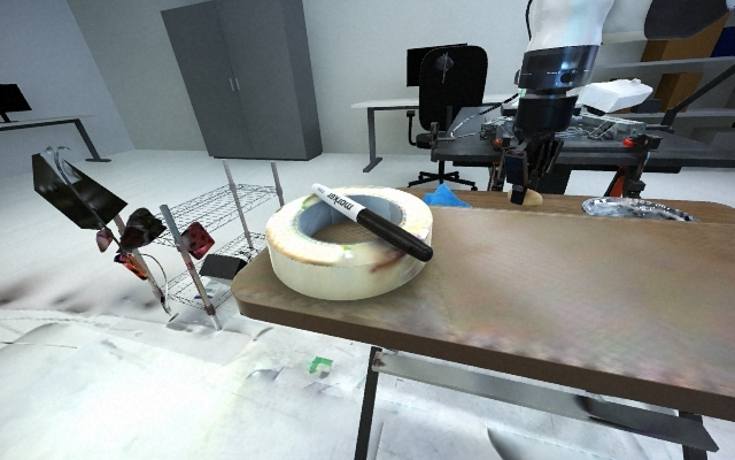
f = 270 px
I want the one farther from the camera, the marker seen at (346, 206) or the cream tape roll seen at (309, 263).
marker
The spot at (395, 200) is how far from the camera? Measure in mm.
208
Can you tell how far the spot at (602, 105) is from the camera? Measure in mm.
317
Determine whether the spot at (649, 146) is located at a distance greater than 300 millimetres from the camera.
Yes
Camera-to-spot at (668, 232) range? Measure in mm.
190
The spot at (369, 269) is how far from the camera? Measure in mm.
141
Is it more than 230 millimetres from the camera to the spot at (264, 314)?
No
